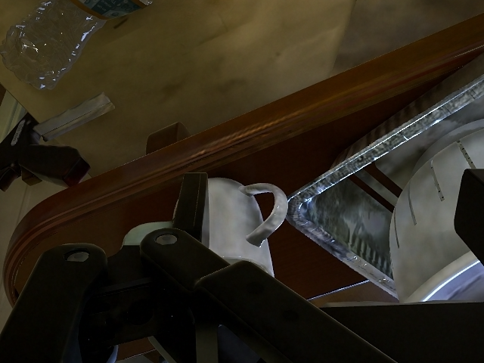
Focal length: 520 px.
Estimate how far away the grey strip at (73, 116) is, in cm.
59.8
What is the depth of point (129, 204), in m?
0.478
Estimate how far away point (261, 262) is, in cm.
39.6
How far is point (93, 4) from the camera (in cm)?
45.2
